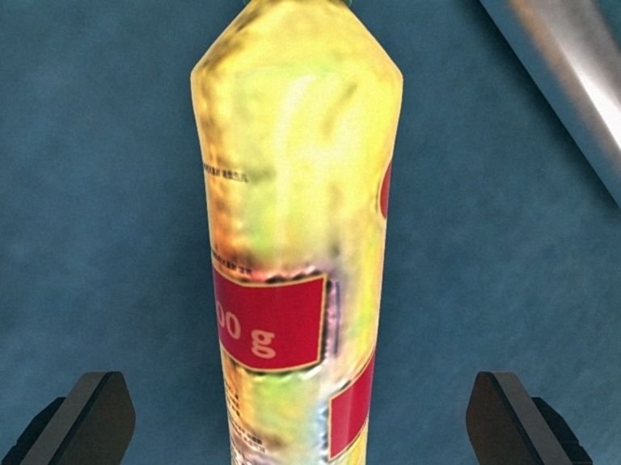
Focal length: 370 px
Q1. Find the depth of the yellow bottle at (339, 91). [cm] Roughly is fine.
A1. The depth at the yellow bottle at (339, 91) is 8cm.

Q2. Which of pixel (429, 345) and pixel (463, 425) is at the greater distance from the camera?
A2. Between pixel (429, 345) and pixel (463, 425), the object deeper in the scene is pixel (463, 425).

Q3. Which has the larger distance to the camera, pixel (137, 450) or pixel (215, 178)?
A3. Between pixel (137, 450) and pixel (215, 178), the greater distance from the camera belongs to pixel (137, 450).

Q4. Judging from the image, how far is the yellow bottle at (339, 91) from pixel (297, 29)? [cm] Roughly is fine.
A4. Measured point to point, the yellow bottle at (339, 91) and pixel (297, 29) are 2cm apart.

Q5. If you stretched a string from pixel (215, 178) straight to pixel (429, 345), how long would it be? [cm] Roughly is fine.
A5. The actual distance between pixel (215, 178) and pixel (429, 345) is close to 16cm.

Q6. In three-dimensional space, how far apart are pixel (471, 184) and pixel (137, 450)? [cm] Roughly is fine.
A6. The distance from pixel (471, 184) to pixel (137, 450) is 21cm.

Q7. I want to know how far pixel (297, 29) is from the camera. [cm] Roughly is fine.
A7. In this image, the depth of pixel (297, 29) is roughly 8cm.

